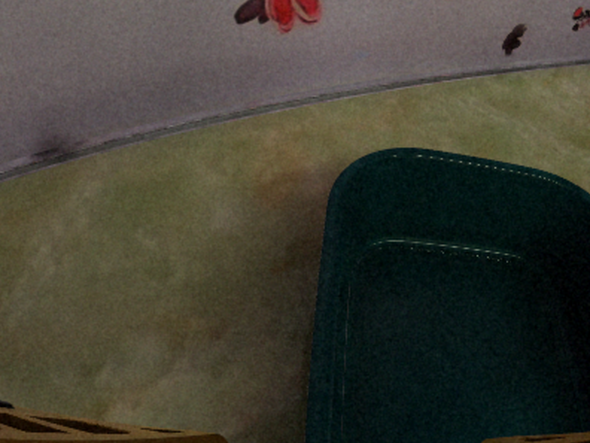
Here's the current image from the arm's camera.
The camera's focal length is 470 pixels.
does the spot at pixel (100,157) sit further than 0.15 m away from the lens Yes.
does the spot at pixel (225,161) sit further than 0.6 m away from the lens No.
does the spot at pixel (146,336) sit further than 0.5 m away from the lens No.
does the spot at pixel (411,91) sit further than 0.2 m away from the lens Yes.
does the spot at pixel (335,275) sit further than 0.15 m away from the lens Yes.
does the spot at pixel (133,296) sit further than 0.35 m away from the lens No.
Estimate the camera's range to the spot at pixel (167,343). 0.231 m.
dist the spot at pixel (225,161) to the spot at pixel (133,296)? 0.117 m.
